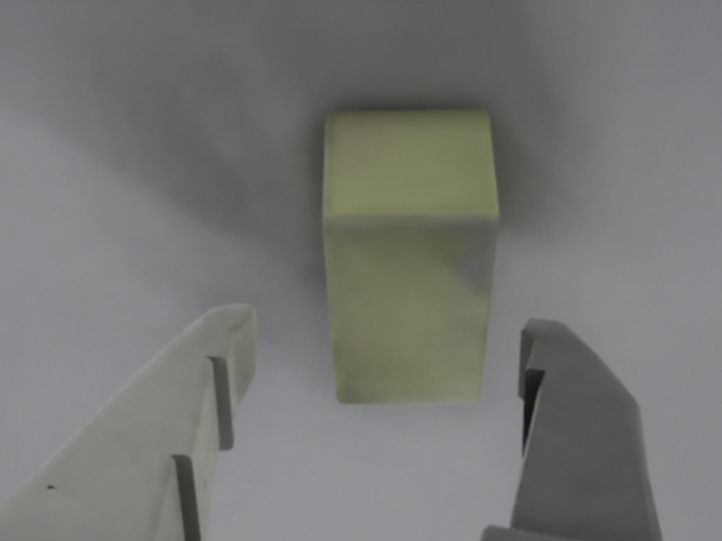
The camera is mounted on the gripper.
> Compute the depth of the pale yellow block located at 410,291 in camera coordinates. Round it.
Close to 6 inches.
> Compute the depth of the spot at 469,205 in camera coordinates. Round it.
Close to 5 inches.
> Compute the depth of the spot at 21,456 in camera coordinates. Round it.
Close to 8 inches.
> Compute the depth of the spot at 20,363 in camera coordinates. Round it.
Close to 7 inches.
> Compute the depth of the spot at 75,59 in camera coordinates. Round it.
Close to 5 inches.
